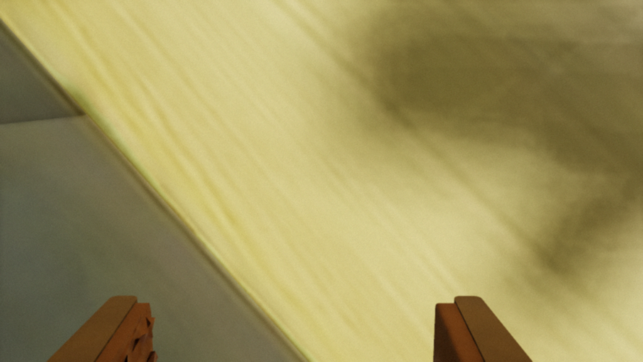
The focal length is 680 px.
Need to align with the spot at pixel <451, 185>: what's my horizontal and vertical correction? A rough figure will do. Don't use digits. four centimetres to the right and zero centimetres up
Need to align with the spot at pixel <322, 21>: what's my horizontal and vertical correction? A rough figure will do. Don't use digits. zero centimetres to the right and five centimetres up
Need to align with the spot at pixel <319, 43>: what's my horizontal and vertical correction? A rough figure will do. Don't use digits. zero centimetres to the right and four centimetres up
